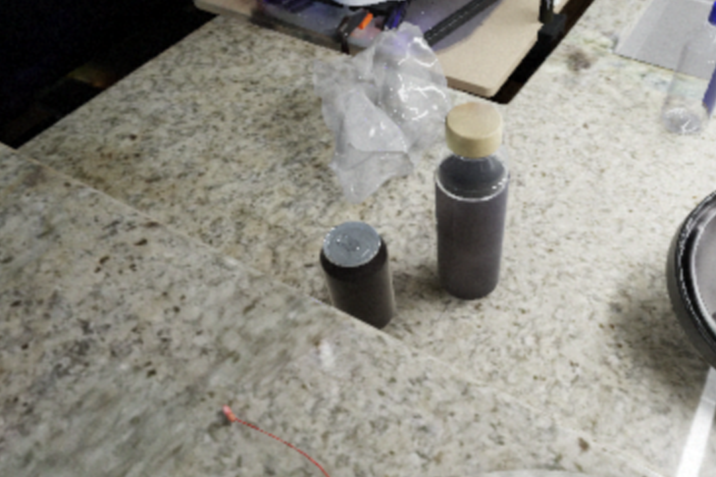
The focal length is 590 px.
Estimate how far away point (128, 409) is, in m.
0.46
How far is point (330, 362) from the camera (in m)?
0.48
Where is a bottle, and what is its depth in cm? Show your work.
Pixel: (481, 203)
Endpoints: (435, 221), (506, 221)
Size in pixels = 506 - 435 = 71 px
Physical size ≈ 6.9 cm
Depth = focal length * physical size / size in pixels = 590 * 6.9 / 71 = 57.3 cm
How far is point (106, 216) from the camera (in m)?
0.59
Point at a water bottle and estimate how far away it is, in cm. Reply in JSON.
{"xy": [707, 77], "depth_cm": 76.1}
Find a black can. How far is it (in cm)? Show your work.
Pixel: (369, 269)
Endpoints: (325, 280), (390, 272)
Size in pixels = sqrt((390 - 325)^2 + (280 - 272)^2) = 65 px
Physical size ≈ 6.2 cm
Depth = focal length * physical size / size in pixels = 590 * 6.2 / 65 = 56.3 cm
